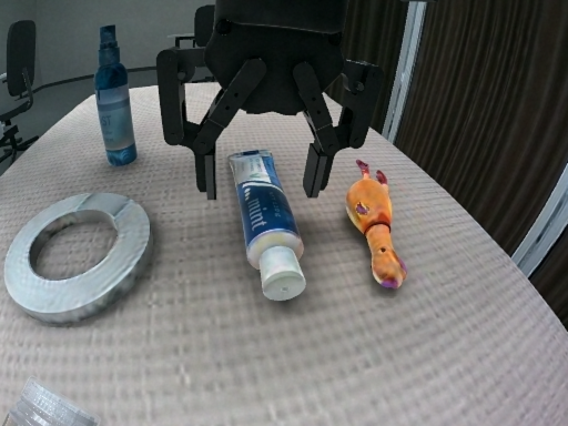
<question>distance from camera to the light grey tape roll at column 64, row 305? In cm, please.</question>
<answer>12.0 centimetres</answer>
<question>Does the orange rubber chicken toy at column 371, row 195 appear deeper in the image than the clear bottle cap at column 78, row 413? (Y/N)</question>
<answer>Y</answer>
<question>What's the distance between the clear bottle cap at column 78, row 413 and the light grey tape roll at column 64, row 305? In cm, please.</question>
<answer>8.2 centimetres</answer>
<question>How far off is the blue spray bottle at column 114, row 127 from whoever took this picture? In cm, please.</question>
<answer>24.0 centimetres</answer>
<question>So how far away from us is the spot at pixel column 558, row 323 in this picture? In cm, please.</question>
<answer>14.8 centimetres</answer>
